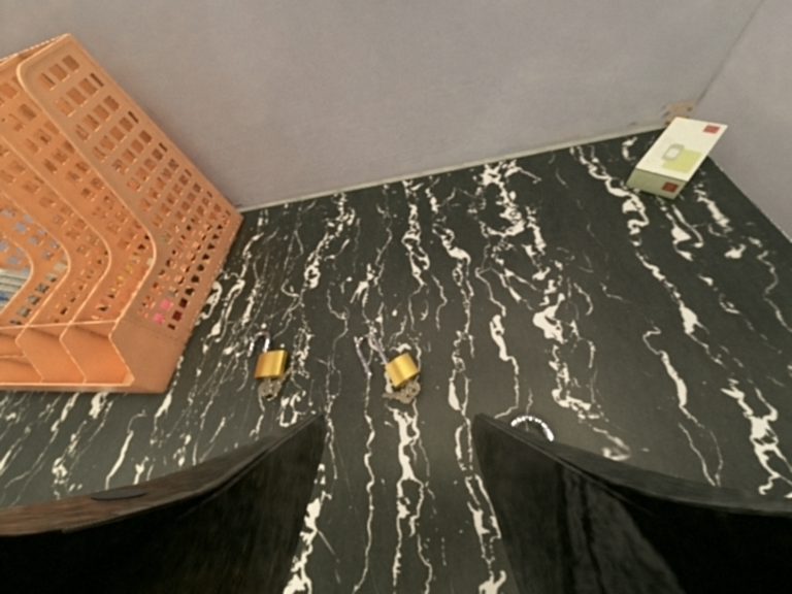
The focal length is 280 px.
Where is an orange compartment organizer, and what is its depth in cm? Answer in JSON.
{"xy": [94, 127], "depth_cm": 38.0}
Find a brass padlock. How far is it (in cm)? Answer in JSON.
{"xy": [266, 365], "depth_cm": 33.8}
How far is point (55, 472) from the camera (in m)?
0.348
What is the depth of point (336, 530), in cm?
25.2
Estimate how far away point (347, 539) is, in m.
0.247
